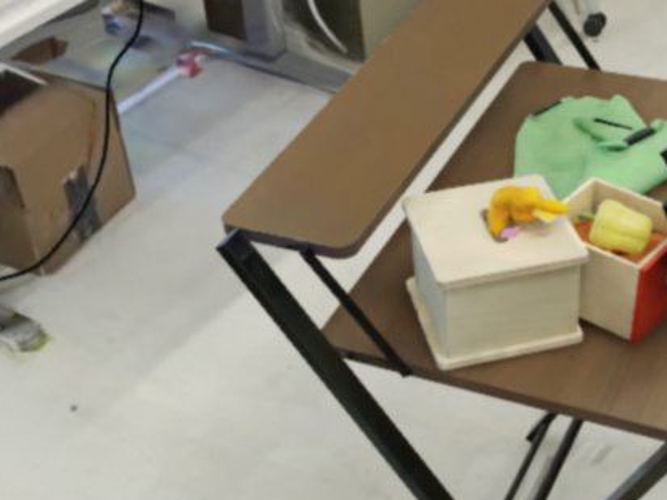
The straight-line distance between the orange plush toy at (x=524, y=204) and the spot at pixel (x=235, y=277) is one hundred forty-one centimetres.
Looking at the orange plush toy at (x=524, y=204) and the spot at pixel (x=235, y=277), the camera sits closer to the orange plush toy at (x=524, y=204).
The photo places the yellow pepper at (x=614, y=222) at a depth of one hundred twenty-three centimetres.
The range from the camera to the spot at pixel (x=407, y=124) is one hundred thirty-six centimetres.
